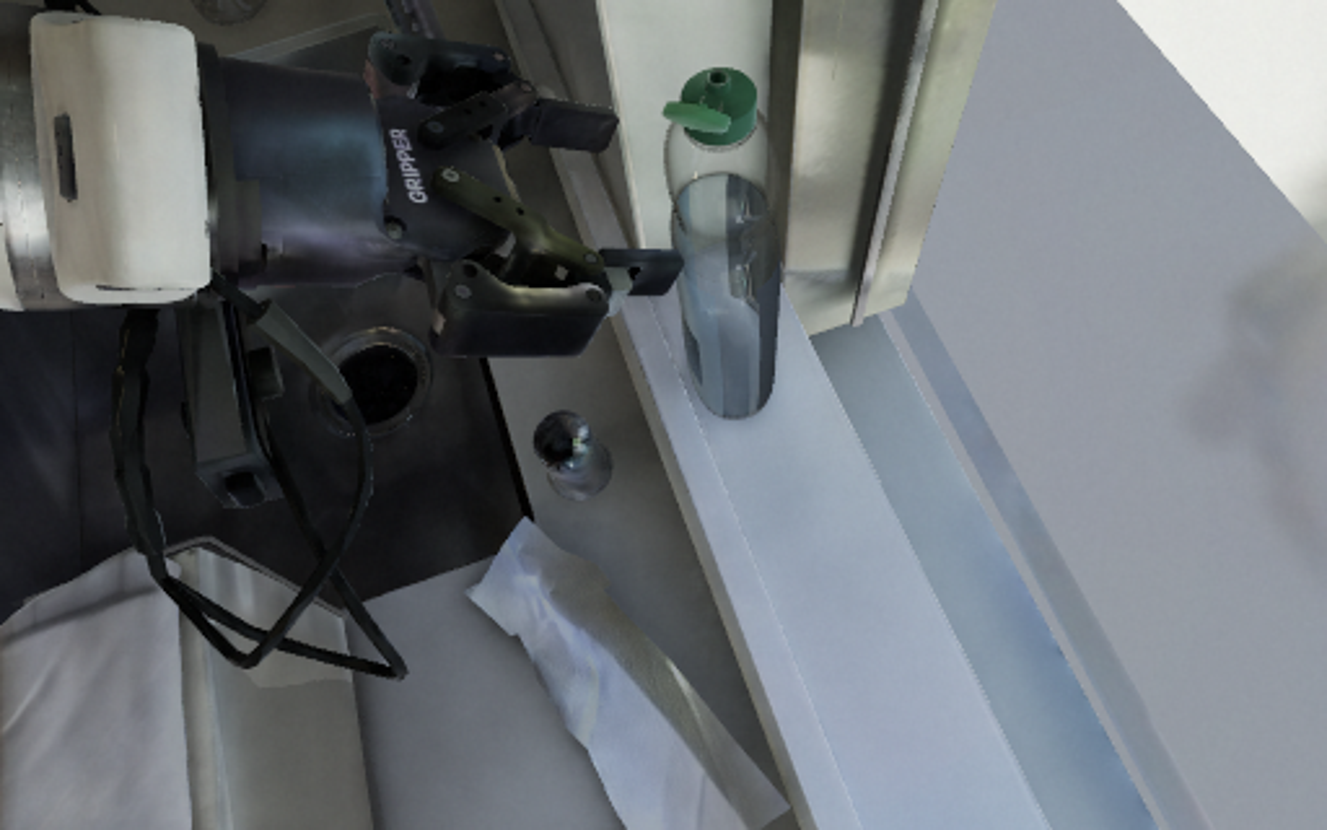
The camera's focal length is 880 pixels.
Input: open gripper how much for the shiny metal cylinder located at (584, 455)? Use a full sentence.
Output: The shiny metal cylinder located at (584, 455) is approximately 3.7 cm in width.
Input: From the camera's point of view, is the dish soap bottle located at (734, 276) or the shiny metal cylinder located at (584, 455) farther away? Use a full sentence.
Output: Of the shiny metal cylinder located at (584, 455) and the dish soap bottle located at (734, 276), the one with the larger depth is the shiny metal cylinder.
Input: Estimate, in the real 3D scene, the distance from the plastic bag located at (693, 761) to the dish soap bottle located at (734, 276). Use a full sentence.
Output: In the real scene, the plastic bag located at (693, 761) and the dish soap bottle located at (734, 276) are separated by 27.1 cm, point to point.
